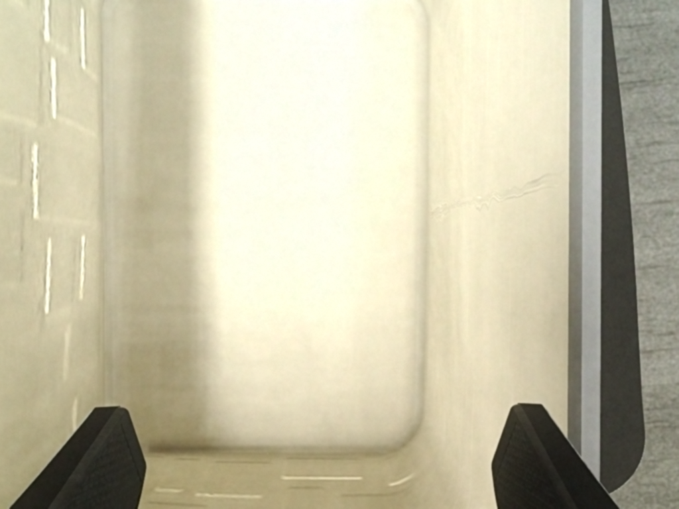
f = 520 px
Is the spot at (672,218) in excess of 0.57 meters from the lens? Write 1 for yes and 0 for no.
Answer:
1
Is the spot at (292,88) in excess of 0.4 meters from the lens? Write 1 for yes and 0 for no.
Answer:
0
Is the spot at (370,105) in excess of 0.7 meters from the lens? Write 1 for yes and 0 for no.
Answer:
0
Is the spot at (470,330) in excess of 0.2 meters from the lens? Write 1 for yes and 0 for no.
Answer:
1
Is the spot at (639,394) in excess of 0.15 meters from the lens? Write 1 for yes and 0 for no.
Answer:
1
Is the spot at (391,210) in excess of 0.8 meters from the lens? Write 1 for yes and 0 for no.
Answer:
0
